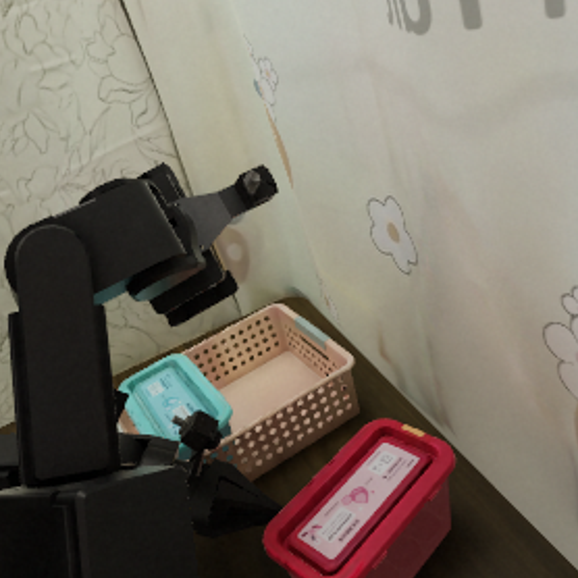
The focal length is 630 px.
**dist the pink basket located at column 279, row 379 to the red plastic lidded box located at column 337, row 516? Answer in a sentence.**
The real-world distance between the pink basket located at column 279, row 379 and the red plastic lidded box located at column 337, row 516 is approximately 35.7 centimetres.

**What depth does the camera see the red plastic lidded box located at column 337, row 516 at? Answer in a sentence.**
The z-distance from the camera to the red plastic lidded box located at column 337, row 516 is 56.3 centimetres.

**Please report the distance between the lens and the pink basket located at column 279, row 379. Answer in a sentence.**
The image puts the pink basket located at column 279, row 379 at a depth of 90.9 centimetres.

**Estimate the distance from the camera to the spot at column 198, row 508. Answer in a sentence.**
As far as I can tell, the spot at column 198, row 508 is 57.1 centimetres from the camera.

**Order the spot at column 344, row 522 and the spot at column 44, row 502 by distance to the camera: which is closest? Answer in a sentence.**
Of the spot at column 344, row 522 and the spot at column 44, row 502, the shallower in depth is the spot at column 44, row 502.

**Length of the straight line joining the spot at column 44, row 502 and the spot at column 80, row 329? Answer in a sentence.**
The real-world distance between the spot at column 44, row 502 and the spot at column 80, row 329 is approximately 9.8 centimetres.

